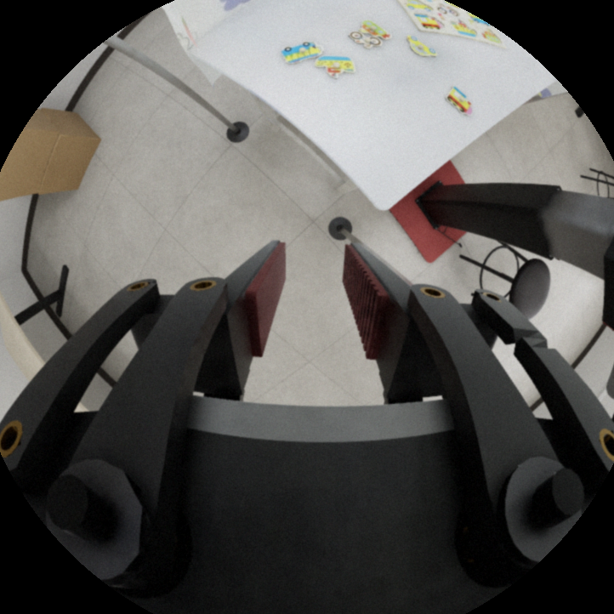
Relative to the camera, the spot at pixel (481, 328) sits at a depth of 1.8 inches.
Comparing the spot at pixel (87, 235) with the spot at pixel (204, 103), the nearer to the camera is the spot at pixel (204, 103).
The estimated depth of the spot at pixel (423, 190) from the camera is 38.5 inches.
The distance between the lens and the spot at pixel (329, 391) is 61.9 inches.
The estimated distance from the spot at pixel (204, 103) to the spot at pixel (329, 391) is 68.5 inches.
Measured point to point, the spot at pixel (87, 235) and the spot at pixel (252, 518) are 79.7 inches apart.
